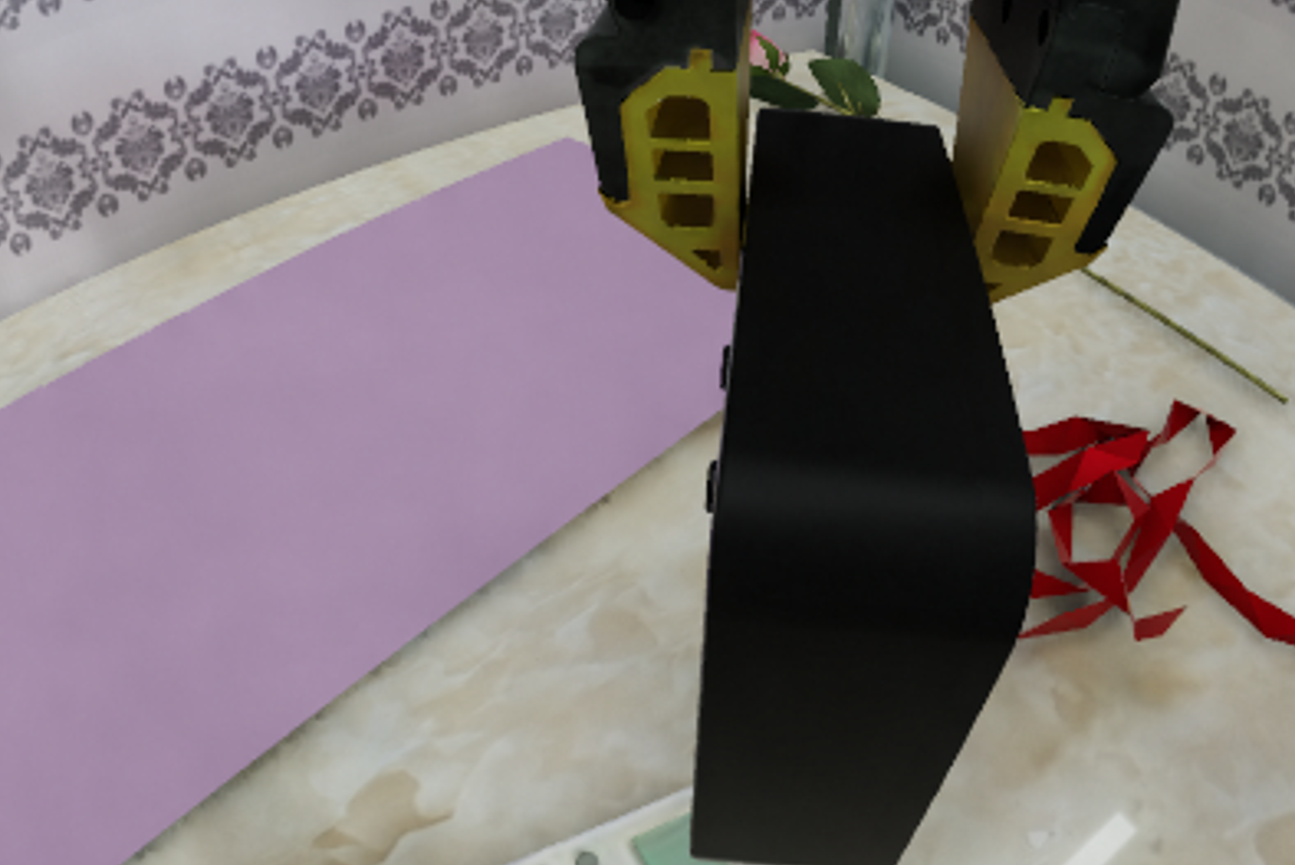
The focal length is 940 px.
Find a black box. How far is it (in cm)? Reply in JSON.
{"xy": [925, 485], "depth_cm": 11.4}
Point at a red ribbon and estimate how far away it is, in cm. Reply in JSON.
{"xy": [1106, 458], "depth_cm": 37.9}
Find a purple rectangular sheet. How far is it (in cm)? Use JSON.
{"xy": [179, 600], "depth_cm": 32.6}
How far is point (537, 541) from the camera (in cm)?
35.5
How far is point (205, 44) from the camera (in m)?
0.460
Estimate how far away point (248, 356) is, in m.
0.423
